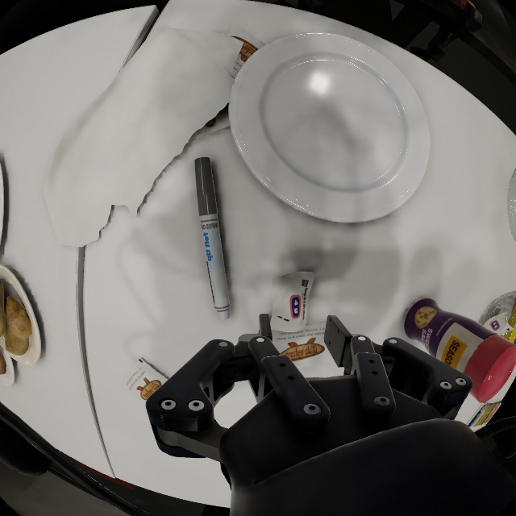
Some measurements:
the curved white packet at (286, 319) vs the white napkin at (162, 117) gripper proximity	The curved white packet
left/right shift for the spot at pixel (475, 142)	Right by 0.230 m
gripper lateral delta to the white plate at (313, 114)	Right by 0.020 m
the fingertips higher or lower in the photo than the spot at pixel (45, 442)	Higher
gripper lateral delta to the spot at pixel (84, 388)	Left by 0.255 m
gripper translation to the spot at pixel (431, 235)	Right by 0.147 m; up by 0.066 m; forward by 0.041 m
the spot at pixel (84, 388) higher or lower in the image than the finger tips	Lower
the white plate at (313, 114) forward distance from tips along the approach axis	0.039 m
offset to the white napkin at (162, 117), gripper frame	Left by 0.110 m; up by 0.167 m; forward by 0.037 m
